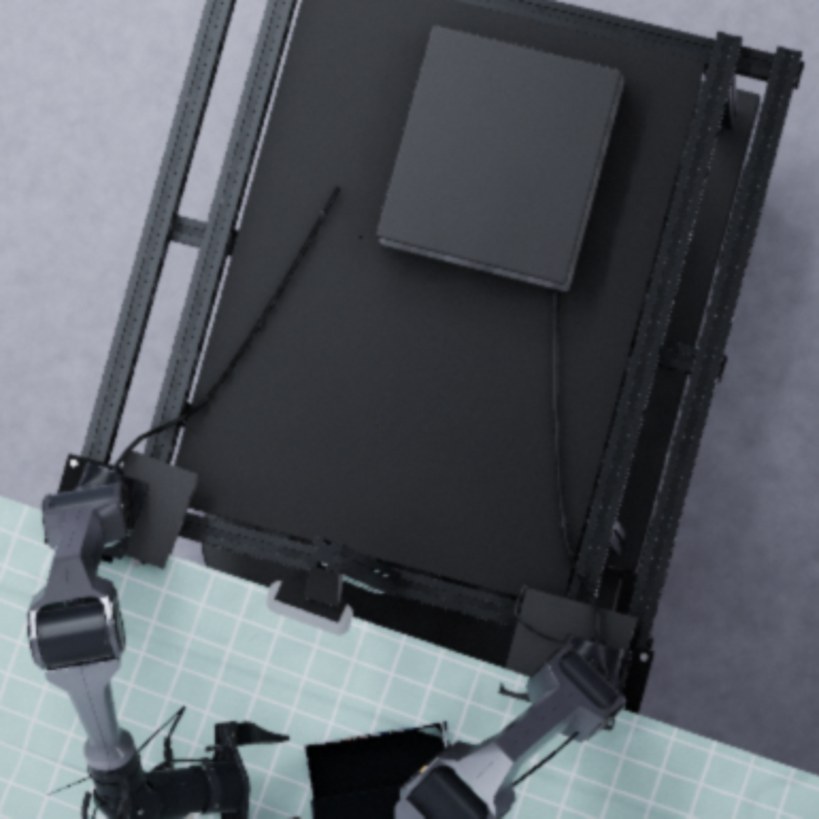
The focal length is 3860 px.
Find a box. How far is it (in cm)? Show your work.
Pixel: (486, 201)
Opposite edges: (470, 267), (529, 47)
Size in pixels = √((529 - 470)² + (267 - 47)²) = 228 px
Actual size ≈ 26.7 cm
Distance = focal length · actual size / size in pixels = 3860 · 26.7 / 228 = 452.0 cm
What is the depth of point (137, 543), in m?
4.51
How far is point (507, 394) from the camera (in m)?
4.53
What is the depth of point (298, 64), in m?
4.61
